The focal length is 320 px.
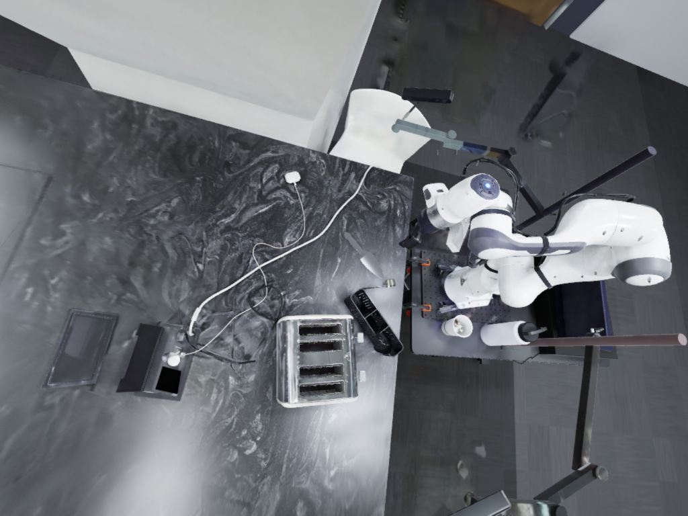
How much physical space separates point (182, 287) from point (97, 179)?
486mm

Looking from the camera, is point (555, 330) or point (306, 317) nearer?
point (306, 317)

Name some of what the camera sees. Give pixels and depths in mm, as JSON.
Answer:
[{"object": "black outlet box lid", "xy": [143, 357], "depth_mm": 990}, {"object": "white drinking bottle", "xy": [494, 334], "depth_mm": 1346}, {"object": "cake server", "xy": [367, 261], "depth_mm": 1288}, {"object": "white paper cup", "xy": [447, 330], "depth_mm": 1352}]

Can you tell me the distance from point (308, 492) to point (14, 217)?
128.7 centimetres

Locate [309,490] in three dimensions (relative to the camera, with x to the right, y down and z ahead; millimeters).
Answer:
(-111, 746, 1034)

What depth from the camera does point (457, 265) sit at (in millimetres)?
1490

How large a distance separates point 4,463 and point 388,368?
1145 millimetres

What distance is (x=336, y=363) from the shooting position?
3.254 ft

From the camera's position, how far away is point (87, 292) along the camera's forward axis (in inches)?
40.29

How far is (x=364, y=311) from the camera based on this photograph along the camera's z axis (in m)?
1.227

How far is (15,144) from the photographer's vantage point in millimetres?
1085

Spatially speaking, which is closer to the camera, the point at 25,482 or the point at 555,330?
the point at 25,482

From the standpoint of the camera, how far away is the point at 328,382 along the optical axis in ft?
3.179

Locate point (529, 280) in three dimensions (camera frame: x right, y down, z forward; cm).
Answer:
(58.4, 7.1, 101.5)

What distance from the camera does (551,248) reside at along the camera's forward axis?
758 mm

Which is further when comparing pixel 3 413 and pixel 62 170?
pixel 62 170

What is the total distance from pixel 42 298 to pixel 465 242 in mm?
1628

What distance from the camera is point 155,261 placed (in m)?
1.099
